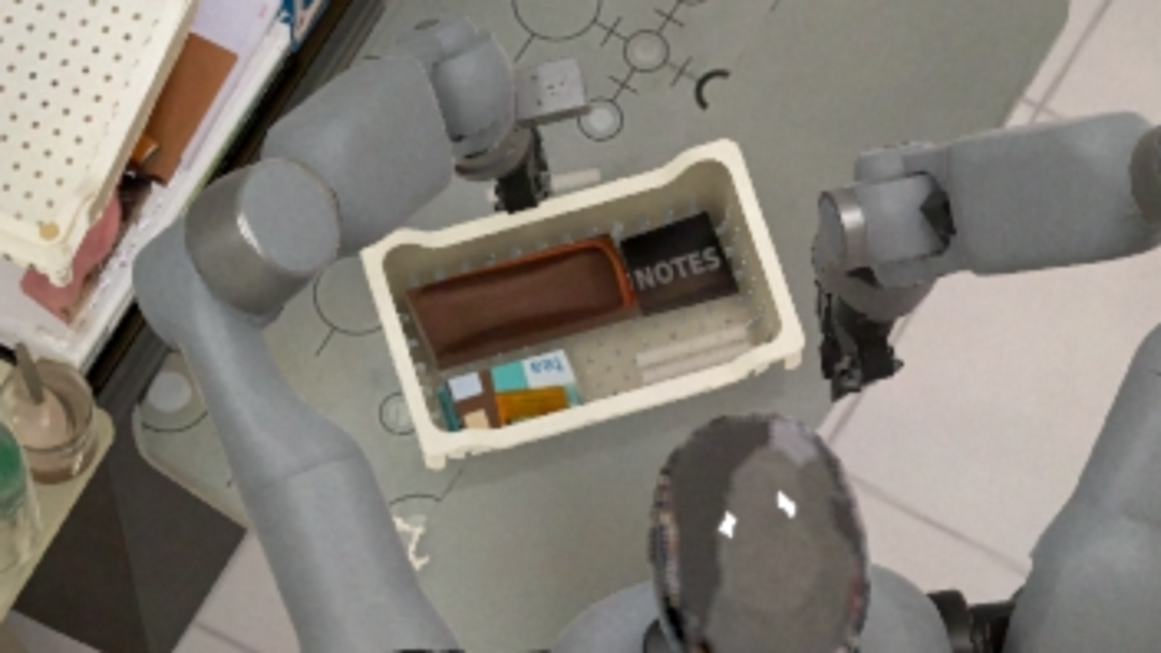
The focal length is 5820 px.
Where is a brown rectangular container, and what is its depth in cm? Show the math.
Pixel: (565, 298)
Endpoints: (419, 332), (626, 273)
Apparent size = sqrt((626 - 419)^2 + (332 - 273)^2) = 215 px
Real size ≈ 16.6 cm
Depth = focal length * real size / apparent size = 5820 * 16.6 / 215 = 449.4 cm
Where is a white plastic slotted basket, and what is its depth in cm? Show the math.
Pixel: (704, 183)
Endpoints: (392, 356), (774, 248)
Apparent size = sqrt((774 - 392)^2 + (356 - 248)^2) = 397 px
Real size ≈ 30.3 cm
Depth = focal length * real size / apparent size = 5820 * 30.3 / 397 = 444.2 cm
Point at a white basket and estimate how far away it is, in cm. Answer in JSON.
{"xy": [57, 107], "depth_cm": 441.6}
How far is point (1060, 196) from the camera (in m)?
3.902
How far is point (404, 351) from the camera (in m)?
4.411
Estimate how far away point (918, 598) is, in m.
3.760
